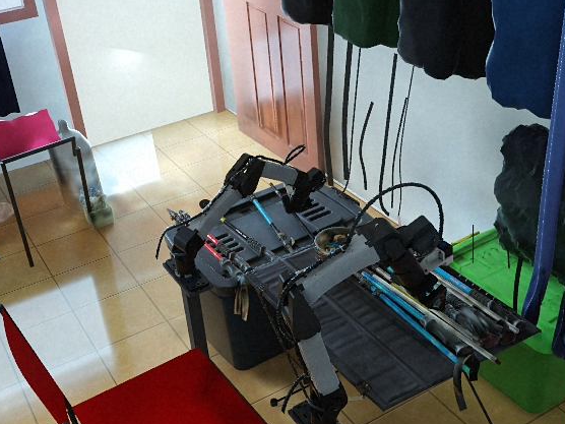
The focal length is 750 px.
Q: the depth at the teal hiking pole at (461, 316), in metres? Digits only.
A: 2.12
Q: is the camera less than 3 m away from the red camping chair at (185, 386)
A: yes
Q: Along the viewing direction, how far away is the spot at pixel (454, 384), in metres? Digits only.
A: 1.98
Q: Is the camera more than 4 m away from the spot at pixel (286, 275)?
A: no
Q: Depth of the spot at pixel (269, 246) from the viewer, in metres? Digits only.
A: 2.70
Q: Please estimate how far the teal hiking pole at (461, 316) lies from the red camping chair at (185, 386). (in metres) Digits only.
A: 0.82
